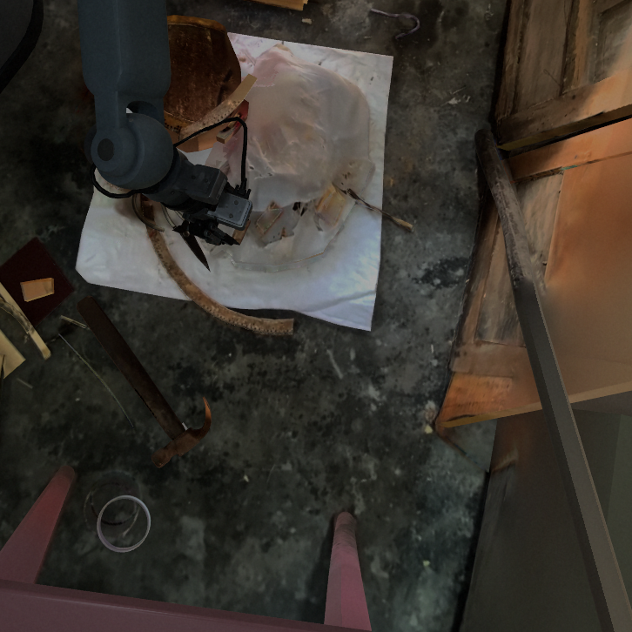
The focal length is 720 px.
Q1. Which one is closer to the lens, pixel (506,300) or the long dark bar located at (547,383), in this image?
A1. The long dark bar located at (547,383).

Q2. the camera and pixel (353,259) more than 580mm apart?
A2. Yes.

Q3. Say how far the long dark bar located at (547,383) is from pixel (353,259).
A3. Approximately 444mm.

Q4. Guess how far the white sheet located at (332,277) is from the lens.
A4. Approximately 1269mm.

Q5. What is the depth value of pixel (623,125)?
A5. Approximately 1002mm.

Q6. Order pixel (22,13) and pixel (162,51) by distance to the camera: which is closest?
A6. Pixel (162,51).

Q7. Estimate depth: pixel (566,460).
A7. Approximately 874mm.

